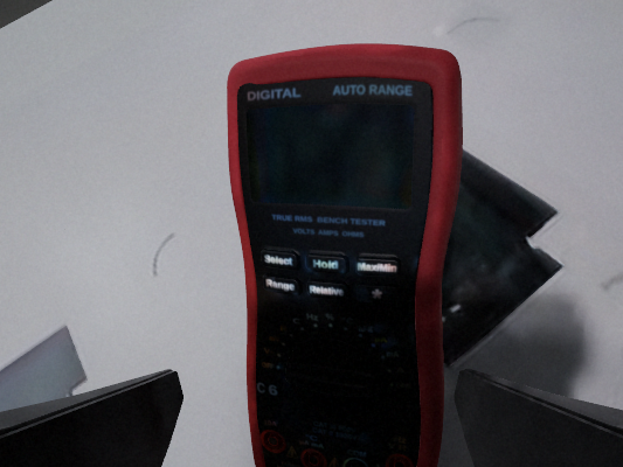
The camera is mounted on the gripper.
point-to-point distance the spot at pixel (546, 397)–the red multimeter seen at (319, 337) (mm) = 96
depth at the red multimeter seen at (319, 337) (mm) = 167
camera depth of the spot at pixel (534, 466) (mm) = 79
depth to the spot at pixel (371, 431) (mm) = 174
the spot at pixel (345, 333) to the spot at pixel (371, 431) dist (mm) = 42
